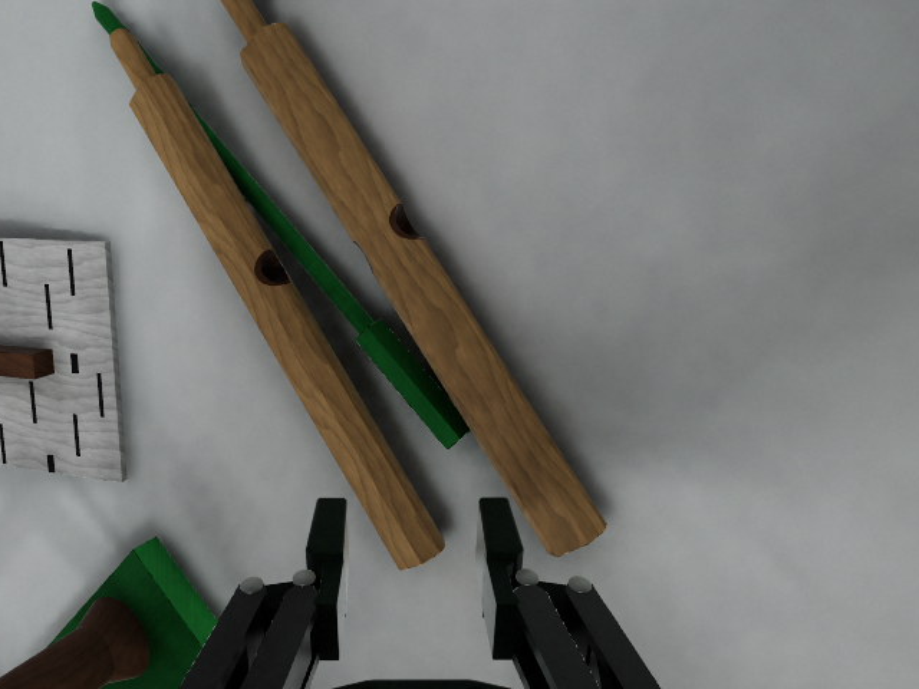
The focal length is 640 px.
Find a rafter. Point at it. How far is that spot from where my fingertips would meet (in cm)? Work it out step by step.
Where the fingertips would meet: at (412, 533), depth ~ 15.2 cm
Rafter: at (184, 144), depth ~ 19.4 cm
Forward = object depth - fingertip depth = 19.4 - 15.2 = 4.2 cm
Right of the fingertips ~ -6.8 cm
Down from the fingertips ~ -10.6 cm
Distance = sqrt(forward**2 + right**2 + down**2) = sqrt(4.2**2 + (-6.8)**2 + (-10.6)**2) = 13.3 cm
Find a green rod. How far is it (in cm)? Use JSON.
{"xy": [430, 402], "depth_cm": 18.1}
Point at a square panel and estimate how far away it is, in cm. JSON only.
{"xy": [30, 355], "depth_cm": 24.4}
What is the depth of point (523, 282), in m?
0.174
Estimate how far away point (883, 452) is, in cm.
14.4
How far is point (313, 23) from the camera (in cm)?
18.9
